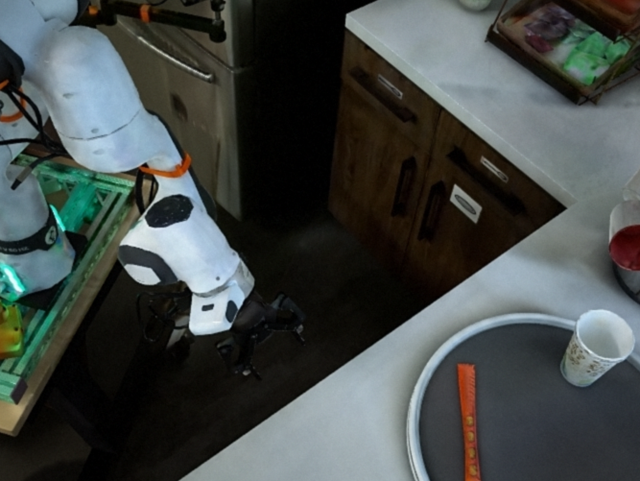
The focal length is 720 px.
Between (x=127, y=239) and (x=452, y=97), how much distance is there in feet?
2.84

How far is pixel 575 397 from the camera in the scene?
3.808 ft

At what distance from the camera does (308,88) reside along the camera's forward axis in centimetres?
210.2

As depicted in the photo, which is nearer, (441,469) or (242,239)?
(441,469)

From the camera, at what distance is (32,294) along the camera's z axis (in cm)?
134.5

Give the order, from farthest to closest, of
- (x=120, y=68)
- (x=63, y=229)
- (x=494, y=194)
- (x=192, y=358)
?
(x=192, y=358) → (x=494, y=194) → (x=63, y=229) → (x=120, y=68)

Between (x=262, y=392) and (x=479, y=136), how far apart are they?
0.98 meters

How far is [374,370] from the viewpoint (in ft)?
3.93

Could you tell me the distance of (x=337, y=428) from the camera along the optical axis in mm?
1133

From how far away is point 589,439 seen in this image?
1119mm

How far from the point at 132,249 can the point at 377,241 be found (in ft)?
4.06

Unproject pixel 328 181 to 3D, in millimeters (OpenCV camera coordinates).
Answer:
(31, -206, 2534)

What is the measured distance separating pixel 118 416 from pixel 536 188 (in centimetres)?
116.9

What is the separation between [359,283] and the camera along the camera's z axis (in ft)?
7.69

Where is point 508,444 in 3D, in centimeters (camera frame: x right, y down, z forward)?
(29.2, 31.6, 110.7)

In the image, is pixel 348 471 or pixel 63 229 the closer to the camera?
pixel 348 471

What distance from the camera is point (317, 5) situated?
188.8 centimetres

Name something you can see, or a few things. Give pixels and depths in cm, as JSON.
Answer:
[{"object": "paper cup", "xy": [605, 337], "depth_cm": 114.9}, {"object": "cabinet door", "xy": [381, 176], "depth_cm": 201.2}, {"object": "drawer", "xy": [506, 185], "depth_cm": 160.3}]
